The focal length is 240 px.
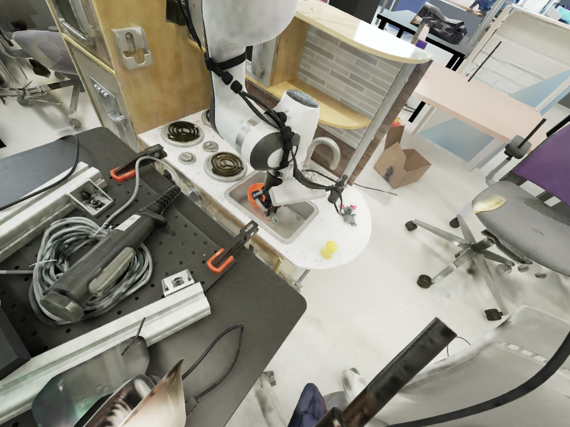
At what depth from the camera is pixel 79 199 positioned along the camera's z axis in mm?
397

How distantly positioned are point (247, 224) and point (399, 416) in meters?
0.393

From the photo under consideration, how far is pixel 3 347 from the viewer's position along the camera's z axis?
0.242 m

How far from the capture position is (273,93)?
0.636 meters

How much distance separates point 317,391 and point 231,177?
0.579 m

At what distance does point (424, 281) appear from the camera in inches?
51.07

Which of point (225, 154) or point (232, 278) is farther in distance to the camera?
point (225, 154)

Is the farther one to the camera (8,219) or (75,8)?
(75,8)

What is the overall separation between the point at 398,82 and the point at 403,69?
0.026 metres

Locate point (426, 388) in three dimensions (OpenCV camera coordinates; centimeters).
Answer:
(19.4, 24.1, 32.9)

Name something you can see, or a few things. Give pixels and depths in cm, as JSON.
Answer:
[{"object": "swivel chair", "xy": [531, 226], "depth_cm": 98.3}, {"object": "open cardboard box", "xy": [391, 159], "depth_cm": 174.3}, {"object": "black handheld controller", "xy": [58, 295], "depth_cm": 26.7}, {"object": "curved shell", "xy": [102, 377], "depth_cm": 25.4}]

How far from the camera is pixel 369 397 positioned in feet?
0.611

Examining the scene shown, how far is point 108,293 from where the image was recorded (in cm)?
33.2

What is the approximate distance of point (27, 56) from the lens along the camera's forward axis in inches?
51.29

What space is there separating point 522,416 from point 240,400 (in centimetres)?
36.4

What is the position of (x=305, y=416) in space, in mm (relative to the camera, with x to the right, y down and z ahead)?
(35, 343, 404)

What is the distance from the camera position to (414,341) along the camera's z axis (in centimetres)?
18.4
